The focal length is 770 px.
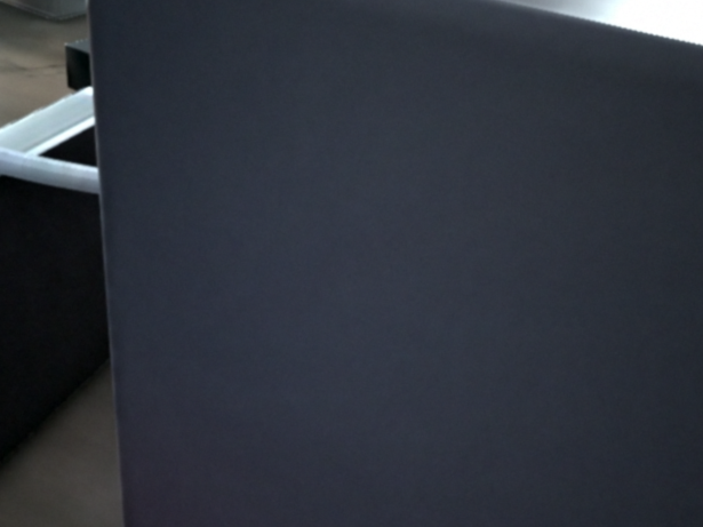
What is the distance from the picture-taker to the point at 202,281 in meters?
0.067

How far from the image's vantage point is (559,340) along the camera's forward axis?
5.9 cm

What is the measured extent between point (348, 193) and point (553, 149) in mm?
15

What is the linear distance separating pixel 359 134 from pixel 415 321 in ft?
0.051

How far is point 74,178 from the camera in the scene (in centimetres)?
12.8

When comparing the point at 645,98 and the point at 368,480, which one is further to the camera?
the point at 368,480

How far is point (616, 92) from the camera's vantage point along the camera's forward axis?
50mm

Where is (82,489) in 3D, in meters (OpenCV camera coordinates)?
(-0.054, 0.045, 0.148)

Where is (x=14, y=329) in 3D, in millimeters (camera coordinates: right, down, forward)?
(-64, 13, 142)

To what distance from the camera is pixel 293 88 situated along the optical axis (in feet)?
0.185

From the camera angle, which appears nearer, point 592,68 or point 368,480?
point 592,68

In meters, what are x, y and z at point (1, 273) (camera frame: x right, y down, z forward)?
(-0.063, 0.002, 0.135)

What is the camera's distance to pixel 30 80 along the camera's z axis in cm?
31.4

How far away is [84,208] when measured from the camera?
6.07 inches

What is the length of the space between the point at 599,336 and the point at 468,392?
11 millimetres

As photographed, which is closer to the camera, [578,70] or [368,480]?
[578,70]

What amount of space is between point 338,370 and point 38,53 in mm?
323

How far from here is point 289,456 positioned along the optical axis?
7.3 cm

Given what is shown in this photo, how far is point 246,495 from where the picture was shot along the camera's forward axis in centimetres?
7.7
